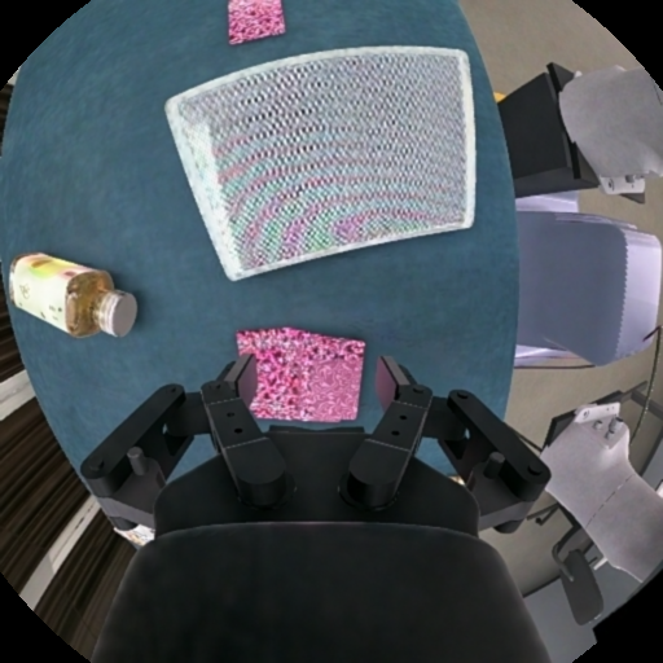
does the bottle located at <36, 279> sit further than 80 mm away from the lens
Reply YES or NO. YES
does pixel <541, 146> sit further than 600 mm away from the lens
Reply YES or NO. NO
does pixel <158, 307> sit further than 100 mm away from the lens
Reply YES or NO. YES
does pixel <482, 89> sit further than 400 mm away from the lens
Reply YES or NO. NO
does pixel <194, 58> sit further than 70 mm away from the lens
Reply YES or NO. YES
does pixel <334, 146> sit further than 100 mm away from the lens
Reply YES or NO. YES
